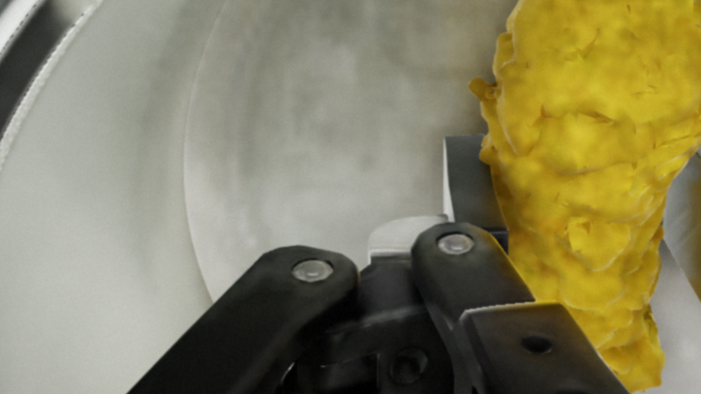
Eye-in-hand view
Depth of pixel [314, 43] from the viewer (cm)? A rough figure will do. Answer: 19 centimeters.
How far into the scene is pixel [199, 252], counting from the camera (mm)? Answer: 197 millimeters.
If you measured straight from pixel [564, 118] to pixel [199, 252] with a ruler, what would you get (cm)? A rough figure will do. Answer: 9 centimeters.
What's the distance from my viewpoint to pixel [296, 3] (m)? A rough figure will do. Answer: 0.18 meters.
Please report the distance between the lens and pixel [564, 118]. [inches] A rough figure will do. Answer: 5 inches.
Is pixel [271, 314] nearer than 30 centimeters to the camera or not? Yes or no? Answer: Yes.
